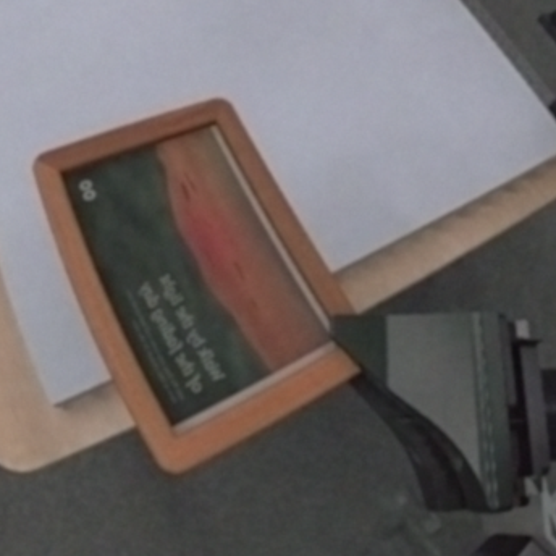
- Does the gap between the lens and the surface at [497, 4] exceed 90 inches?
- No
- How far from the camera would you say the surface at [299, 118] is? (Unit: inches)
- The surface at [299, 118] sits about 15.9 inches away.
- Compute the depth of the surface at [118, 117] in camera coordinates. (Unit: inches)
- I'd say 14.8 inches.
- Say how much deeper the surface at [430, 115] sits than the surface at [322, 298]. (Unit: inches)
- 6.6 inches behind.
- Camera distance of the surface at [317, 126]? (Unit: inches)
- Depth: 15.9 inches.
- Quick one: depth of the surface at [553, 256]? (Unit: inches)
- Roughly 43.6 inches.
